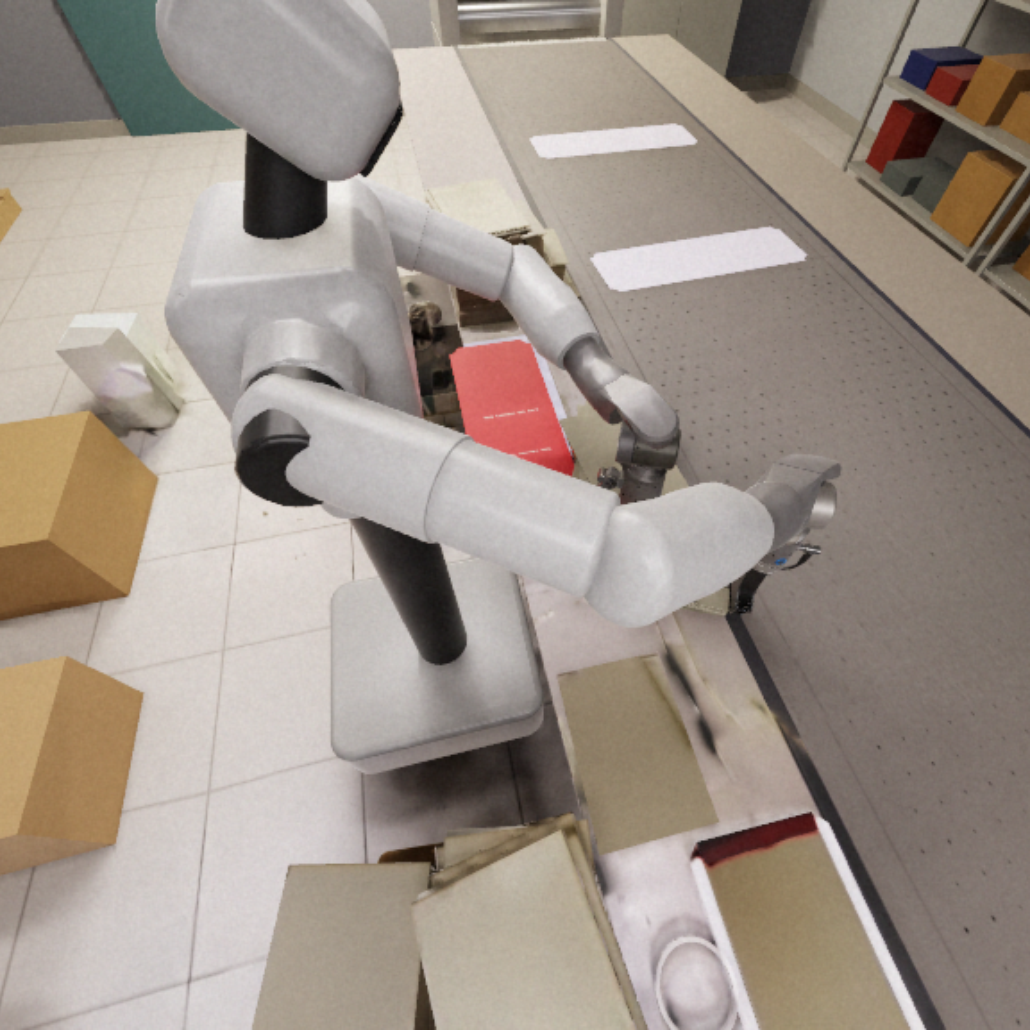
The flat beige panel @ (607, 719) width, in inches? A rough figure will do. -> 6
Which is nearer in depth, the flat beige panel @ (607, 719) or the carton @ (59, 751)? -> flat beige panel
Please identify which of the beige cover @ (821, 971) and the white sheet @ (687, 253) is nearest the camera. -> beige cover
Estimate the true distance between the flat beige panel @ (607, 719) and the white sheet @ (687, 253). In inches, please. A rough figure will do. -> 50
